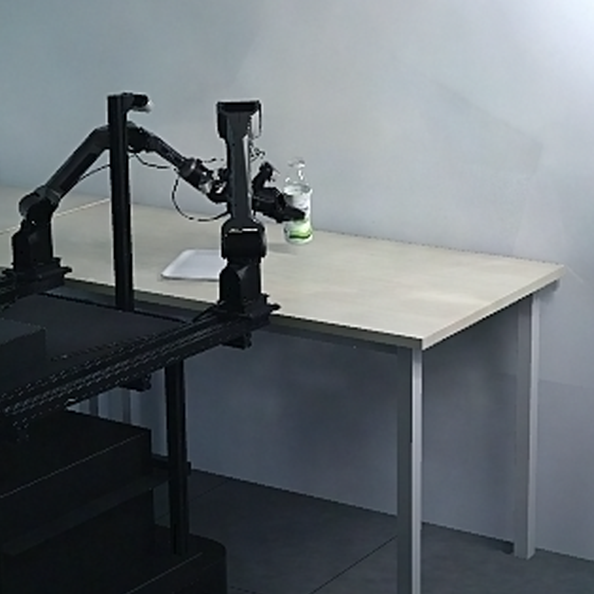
Input: Between the clear bottle located at (299, 229) and the point at (42, 394), what's closest to the camera?
Output: The point at (42, 394).
Input: Compute the depth of the point at (517, 369) in camera coordinates. A rough figure will do.
Output: 15 ft.
Input: Give the depth of the point at (439, 6) relative to the camera. A rough figure will do.
Output: 15 ft.
Input: Which is the far one, the point at (173, 400) or the point at (328, 419)?
Output: The point at (328, 419).
